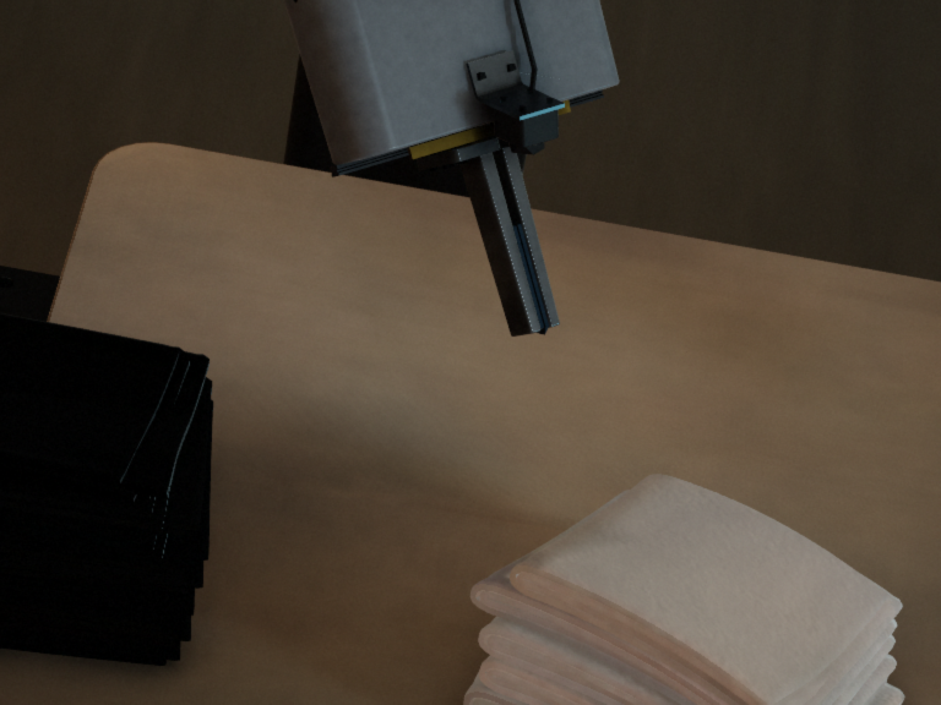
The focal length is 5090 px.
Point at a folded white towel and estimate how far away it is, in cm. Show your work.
Pixel: (783, 602)
Edges: (585, 522), (852, 665)
Span in the image = sqrt((852 - 585)^2 + (665 - 522)^2) = 303 px
Actual span ≈ 14.8 cm
Distance = focal length * actual span / span in the image = 5090 * 14.8 / 303 = 248.6 cm
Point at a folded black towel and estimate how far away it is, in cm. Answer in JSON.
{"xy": [109, 386], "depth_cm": 249.9}
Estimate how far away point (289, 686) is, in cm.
249.6
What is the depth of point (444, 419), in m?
2.688
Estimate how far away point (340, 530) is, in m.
2.599
